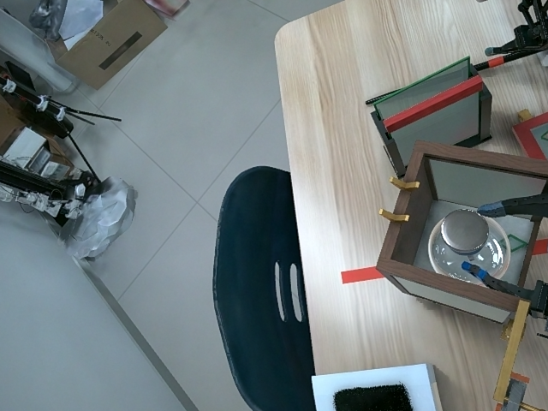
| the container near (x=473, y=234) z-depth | 19 inches |
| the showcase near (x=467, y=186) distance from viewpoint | 23 inches |
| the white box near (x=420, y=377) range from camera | 23 inches |
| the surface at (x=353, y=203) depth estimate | 30 inches |
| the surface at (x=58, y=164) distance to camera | 77 inches |
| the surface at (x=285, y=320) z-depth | 33 inches |
